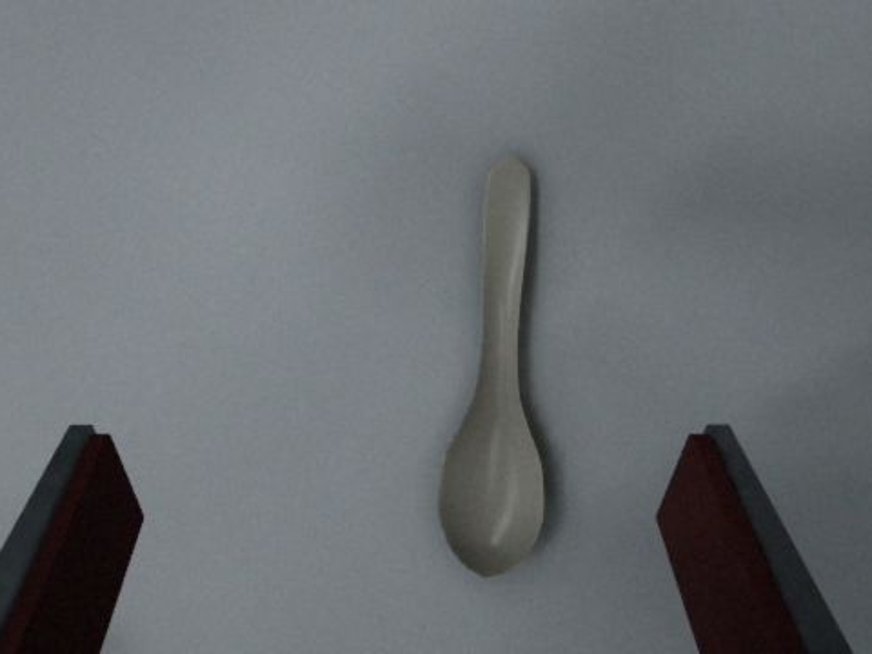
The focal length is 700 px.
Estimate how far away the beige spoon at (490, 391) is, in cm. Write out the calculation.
Real size ≈ 14.0 cm
Edges: (490, 165), (490, 575)
Apparent size = 575 - 165 = 410 px
Depth = focal length * real size / apparent size = 700 * 14.0 / 410 = 23.9 cm
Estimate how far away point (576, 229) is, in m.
0.222
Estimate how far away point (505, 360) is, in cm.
23.4
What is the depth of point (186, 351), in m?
0.273
